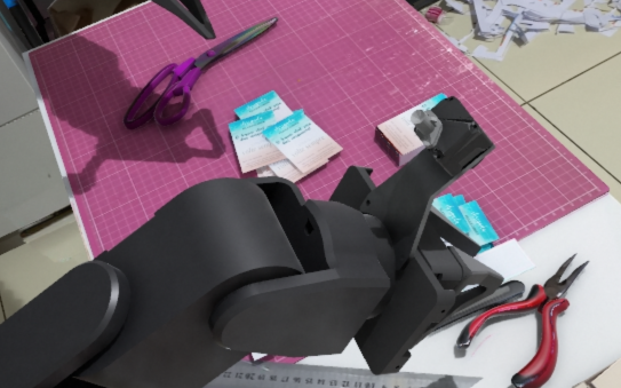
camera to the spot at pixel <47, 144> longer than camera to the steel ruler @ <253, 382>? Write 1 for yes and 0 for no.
1
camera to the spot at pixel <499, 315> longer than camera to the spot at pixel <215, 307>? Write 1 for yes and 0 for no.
1
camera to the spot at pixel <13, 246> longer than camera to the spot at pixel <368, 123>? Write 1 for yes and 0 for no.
1
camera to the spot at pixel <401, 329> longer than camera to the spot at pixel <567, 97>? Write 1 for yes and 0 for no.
0
